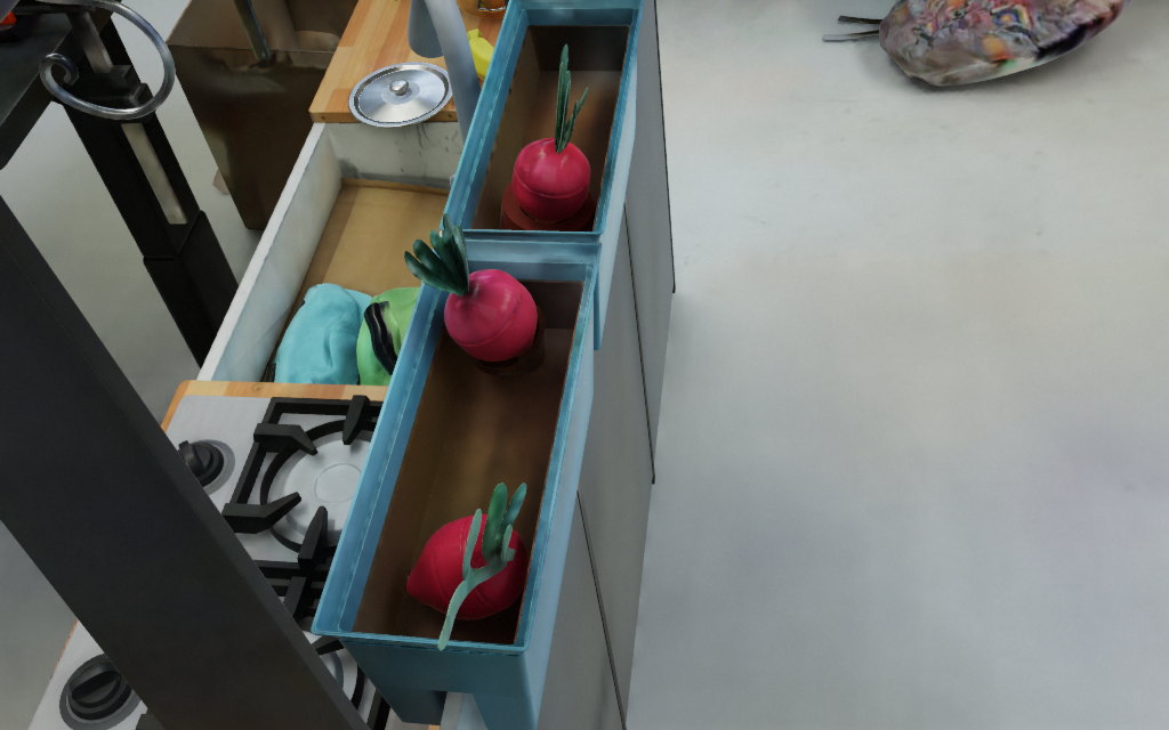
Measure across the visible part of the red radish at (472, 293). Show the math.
True span ~ 4.1 cm
Edges: (445, 322), (497, 269)
Span in pixels = sqrt((497 - 445)**2 + (322 - 269)**2) = 74 px
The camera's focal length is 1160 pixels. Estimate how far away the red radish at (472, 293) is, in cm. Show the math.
Distance from the camera = focal length * true span / span in pixels = 1160 * 4.1 / 74 = 64.3 cm
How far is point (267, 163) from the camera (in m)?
1.713
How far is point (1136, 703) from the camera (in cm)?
120.6
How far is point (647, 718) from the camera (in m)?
1.250
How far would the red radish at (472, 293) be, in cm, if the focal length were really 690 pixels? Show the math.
Distance from the camera = focal length * true span / span in pixels = 690 * 4.1 / 74 = 38.2 cm
